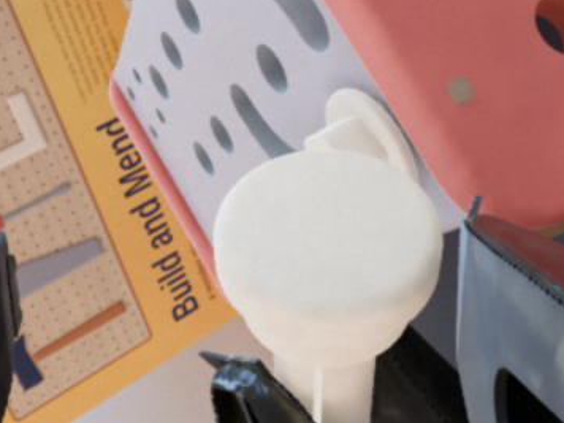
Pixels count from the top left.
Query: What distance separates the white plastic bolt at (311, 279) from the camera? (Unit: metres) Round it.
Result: It's roughly 0.09 metres from the lens.
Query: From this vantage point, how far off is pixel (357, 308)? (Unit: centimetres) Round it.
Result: Somewhere near 9 centimetres.
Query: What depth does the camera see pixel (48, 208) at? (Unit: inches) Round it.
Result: It's 25 inches away.
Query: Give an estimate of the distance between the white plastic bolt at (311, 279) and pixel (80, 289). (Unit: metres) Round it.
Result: Around 0.60 metres, point to point.
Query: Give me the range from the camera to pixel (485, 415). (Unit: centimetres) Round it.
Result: I'd say 8 centimetres.
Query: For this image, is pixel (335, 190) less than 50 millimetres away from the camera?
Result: No
